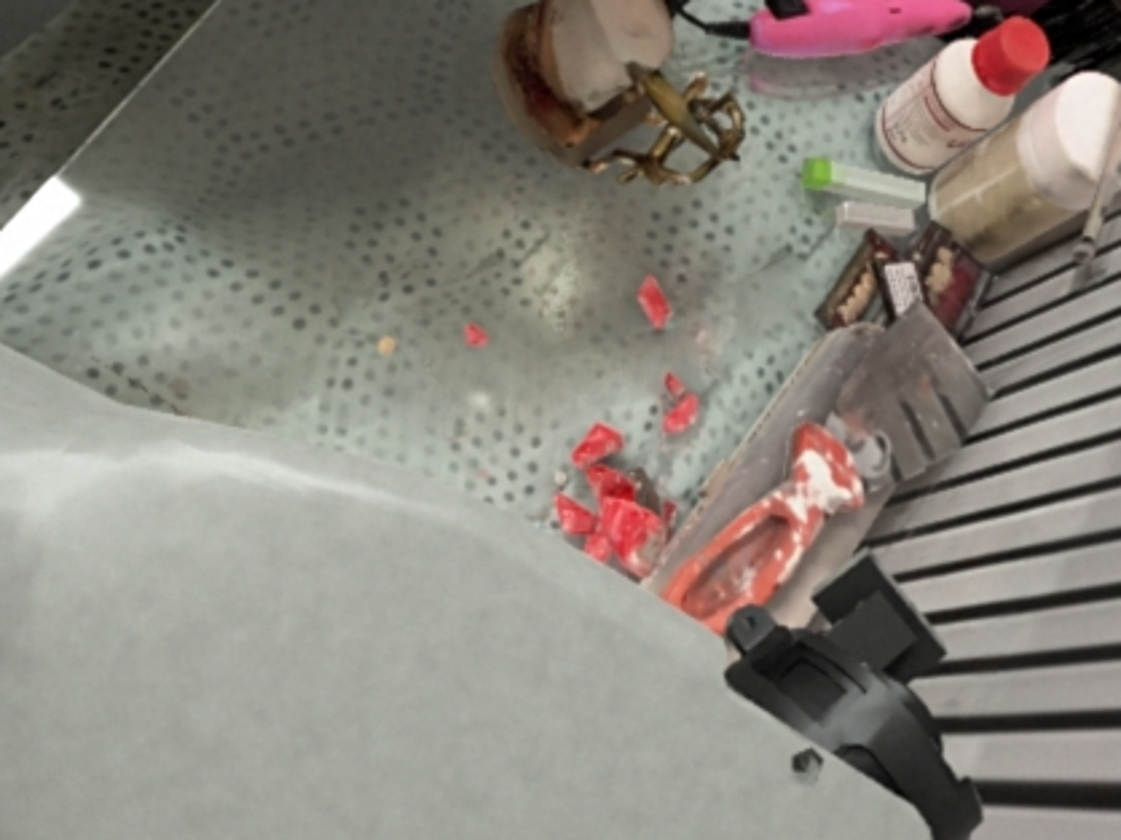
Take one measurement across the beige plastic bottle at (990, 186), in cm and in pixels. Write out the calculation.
Physical size ≈ 5.5 cm
Edges: (970, 150), (1023, 243)
Size in pixels = √((1023 − 970)² + (243 − 150)²) = 107 px
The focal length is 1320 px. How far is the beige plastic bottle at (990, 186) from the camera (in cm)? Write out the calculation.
Depth = focal length × physical size ÷ size in pixels = 1320 × 5.5 ÷ 107 = 67.9 cm
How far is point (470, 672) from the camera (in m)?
0.233
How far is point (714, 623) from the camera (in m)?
0.538
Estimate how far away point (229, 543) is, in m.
0.220
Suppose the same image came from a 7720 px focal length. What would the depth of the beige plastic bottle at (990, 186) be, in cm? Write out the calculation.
Depth = focal length × physical size ÷ size in pixels = 7720 × 5.5 ÷ 107 = 396.8 cm
